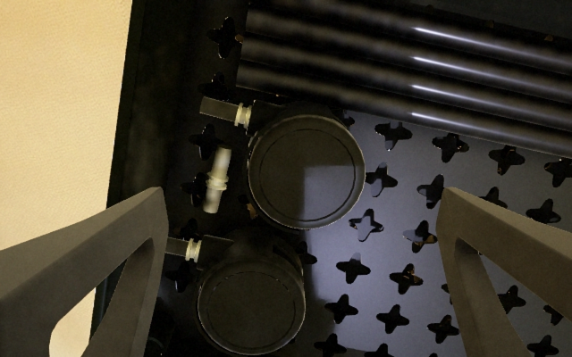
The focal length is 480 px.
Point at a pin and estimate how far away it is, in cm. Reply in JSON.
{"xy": [213, 196], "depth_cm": 20.3}
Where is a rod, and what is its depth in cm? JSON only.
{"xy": [436, 25], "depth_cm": 18.1}
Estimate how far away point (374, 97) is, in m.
0.19
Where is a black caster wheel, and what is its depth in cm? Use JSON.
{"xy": [260, 274], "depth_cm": 18.6}
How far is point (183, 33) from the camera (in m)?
0.18
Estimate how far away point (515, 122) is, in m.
0.19
